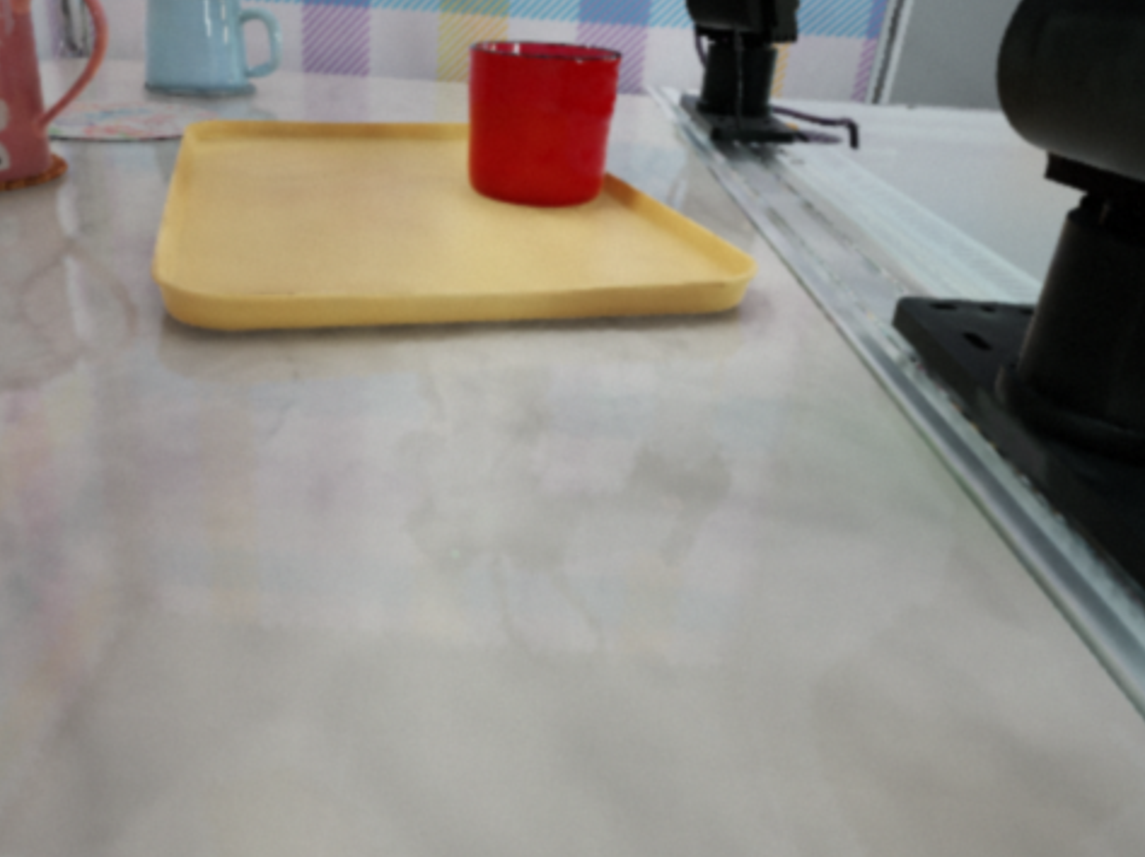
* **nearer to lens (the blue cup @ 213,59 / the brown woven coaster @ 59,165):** brown woven coaster
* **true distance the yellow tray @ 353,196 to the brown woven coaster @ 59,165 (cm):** 19.2
